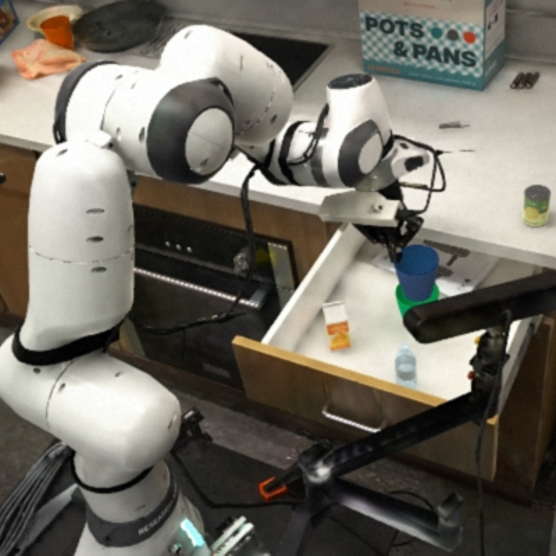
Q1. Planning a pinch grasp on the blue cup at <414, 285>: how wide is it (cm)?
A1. 7

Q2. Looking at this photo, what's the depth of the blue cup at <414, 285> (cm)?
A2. 139

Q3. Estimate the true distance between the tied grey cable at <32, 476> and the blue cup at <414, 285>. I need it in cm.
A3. 71

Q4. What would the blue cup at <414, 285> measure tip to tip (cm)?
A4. 10

